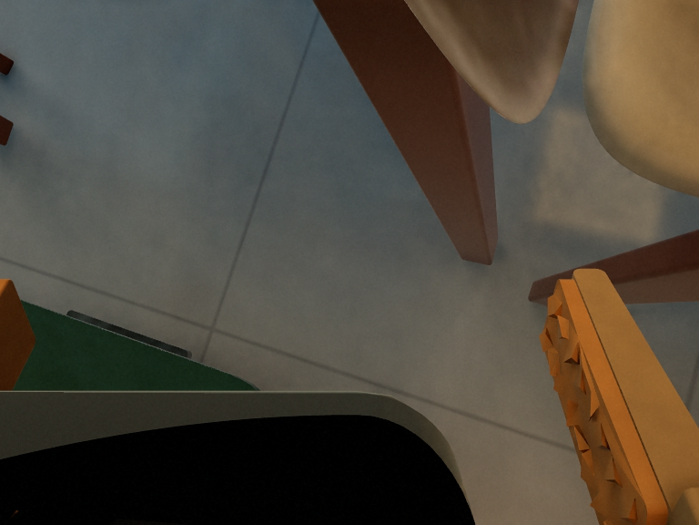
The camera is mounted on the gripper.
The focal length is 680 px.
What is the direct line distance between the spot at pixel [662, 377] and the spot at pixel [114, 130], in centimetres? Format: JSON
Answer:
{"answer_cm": 104.1}
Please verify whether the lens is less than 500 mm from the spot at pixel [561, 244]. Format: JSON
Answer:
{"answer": false}
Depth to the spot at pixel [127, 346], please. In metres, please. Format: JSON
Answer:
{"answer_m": 0.658}
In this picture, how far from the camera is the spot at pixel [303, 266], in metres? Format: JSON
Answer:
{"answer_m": 0.905}
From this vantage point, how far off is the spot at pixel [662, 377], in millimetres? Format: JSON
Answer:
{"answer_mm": 76}
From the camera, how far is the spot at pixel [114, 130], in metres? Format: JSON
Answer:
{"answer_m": 1.018}
